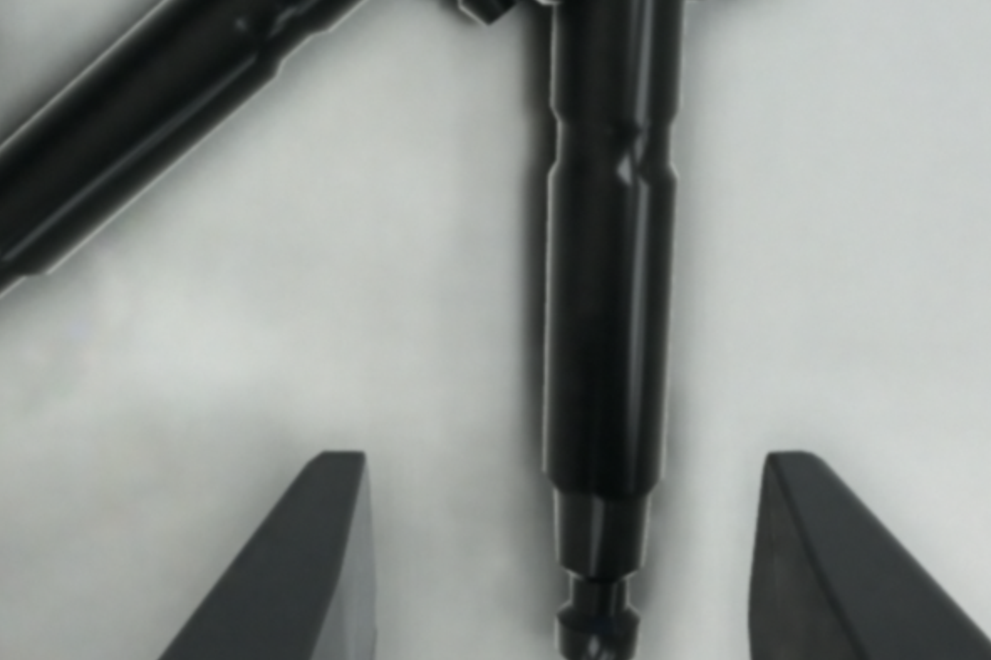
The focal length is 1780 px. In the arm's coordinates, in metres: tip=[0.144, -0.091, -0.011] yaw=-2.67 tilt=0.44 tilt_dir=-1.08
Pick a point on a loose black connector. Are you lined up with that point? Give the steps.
Loose black connector: pixel (614, 314)
Spot straight below the gripper: (560, 479)
Gap right in the image ≈ 0.004 m
Gap up in the image ≈ 0.012 m
Image right, in the arm's axes = (cos(yaw), sin(yaw)) = (cos(-2.67), sin(-2.67)) = (-0.891, -0.454)
Image up, in the arm's axes = (-sin(yaw), cos(yaw)) = (0.454, -0.891)
Move = gap right · image right + gap up · image up = 0.004 · (-0.891, -0.454) + 0.012 · (0.454, -0.891) = (0.002, -0.013) m
New position = tip + move = (0.144, -0.091) + (0.002, -0.013) = (0.146, -0.104) m
Length of the move = √(0.002² + (-0.013)²) = 0.013 m
Lined up (within 0.02 m)? 0.013 < 0.02, so yes
